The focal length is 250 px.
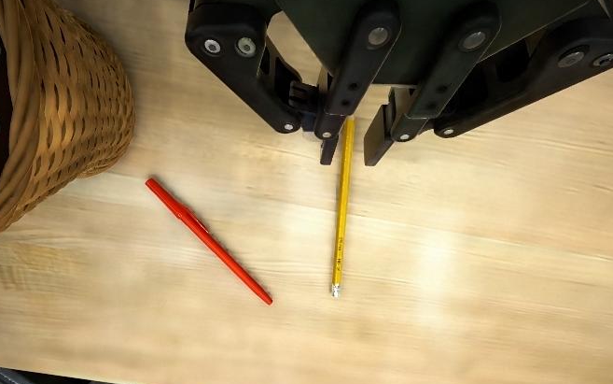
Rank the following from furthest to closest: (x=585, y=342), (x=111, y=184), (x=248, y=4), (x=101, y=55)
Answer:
1. (x=585, y=342)
2. (x=111, y=184)
3. (x=101, y=55)
4. (x=248, y=4)

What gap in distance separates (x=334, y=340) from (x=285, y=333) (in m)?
0.051

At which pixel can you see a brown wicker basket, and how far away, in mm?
(47, 85), 100 mm

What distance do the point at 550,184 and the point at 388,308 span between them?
0.174 metres

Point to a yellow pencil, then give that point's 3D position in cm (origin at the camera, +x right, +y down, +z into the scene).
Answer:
(349, 120), at (3.2, -5.3, 19.4)

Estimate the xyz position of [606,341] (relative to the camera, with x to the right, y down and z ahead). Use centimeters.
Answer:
(30.0, 15.0, 25.2)

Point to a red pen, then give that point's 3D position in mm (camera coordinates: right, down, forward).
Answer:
(239, 270), at (-60, 71, 222)

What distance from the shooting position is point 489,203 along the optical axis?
8.58 inches

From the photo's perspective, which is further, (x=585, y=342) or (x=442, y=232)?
(x=585, y=342)

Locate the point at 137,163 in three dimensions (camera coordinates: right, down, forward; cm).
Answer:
(-14.0, -2.3, 20.7)

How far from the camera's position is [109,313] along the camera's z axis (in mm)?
240

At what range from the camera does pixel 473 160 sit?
20.9 centimetres

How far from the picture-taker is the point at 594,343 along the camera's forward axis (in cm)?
25.3

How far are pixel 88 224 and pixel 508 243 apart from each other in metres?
0.374

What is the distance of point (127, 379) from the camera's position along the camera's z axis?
0.850 feet

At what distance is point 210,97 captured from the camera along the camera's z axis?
0.196 metres

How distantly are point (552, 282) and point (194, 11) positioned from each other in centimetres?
33.7

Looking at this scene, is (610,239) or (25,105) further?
(610,239)

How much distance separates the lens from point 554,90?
92 mm

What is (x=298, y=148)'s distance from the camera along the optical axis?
20.6 cm
